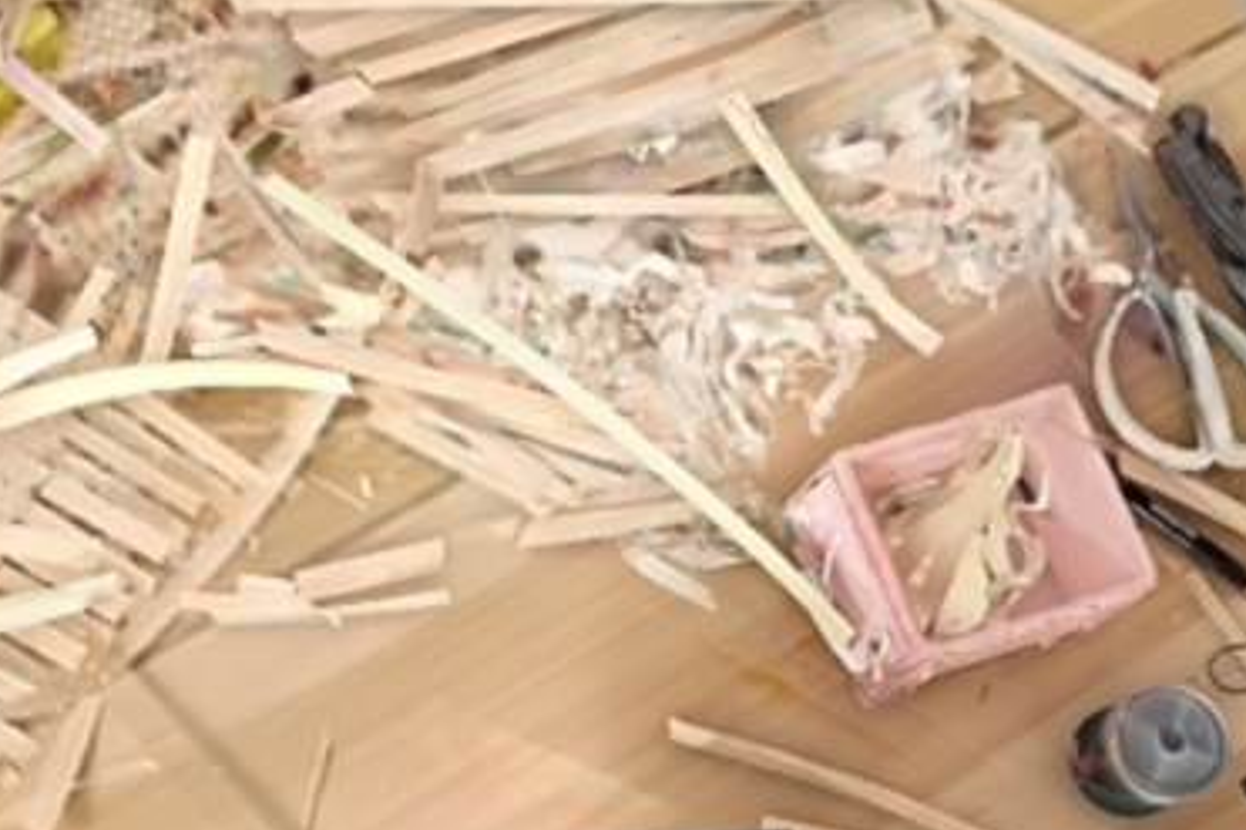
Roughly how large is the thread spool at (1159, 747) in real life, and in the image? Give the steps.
Physical size ≈ 6.2 cm
Edge pixels: (1078, 785), (1222, 719)
Apparent size = √((1222 − 1078)² + (785 − 719)²) = 158 px
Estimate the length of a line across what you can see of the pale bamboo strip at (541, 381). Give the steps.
Physical size ≈ 28.9 cm
Edge pixels: (273, 171), (845, 620)
Apparent size = √((845 − 273)² + (620 − 171)²) = 727 px
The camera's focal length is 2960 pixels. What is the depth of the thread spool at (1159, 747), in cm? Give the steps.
Depth = focal length × physical size ÷ apparent size = 2960 × 6.2 ÷ 158 = 116.2 cm
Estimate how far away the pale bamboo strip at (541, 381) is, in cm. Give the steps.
Depth = focal length × physical size ÷ apparent size = 2960 × 28.9 ÷ 727 = 117.7 cm
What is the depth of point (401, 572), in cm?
117.1
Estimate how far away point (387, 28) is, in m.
1.24
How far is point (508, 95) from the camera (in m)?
1.25
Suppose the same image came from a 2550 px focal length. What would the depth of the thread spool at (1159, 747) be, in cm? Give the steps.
Depth = focal length × physical size ÷ apparent size = 2550 × 6.2 ÷ 158 = 100.1 cm
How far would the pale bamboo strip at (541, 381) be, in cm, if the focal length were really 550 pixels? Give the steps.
Depth = focal length × physical size ÷ apparent size = 550 × 28.9 ÷ 727 = 21.9 cm
